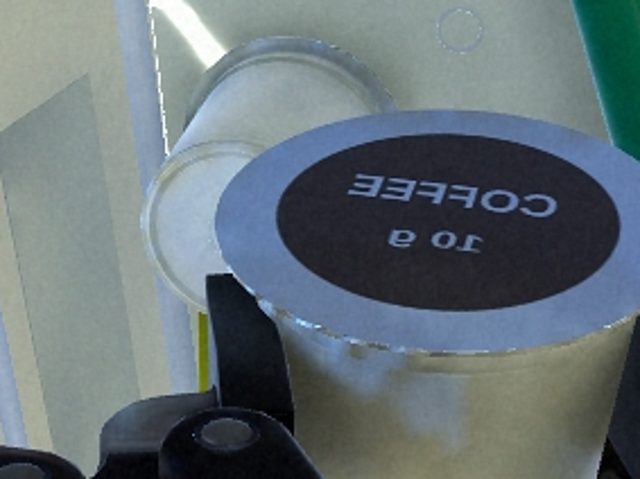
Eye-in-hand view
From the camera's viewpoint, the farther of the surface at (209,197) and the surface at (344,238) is the surface at (209,197).
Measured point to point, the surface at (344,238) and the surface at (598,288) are 3cm apart.
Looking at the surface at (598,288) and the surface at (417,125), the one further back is the surface at (417,125).
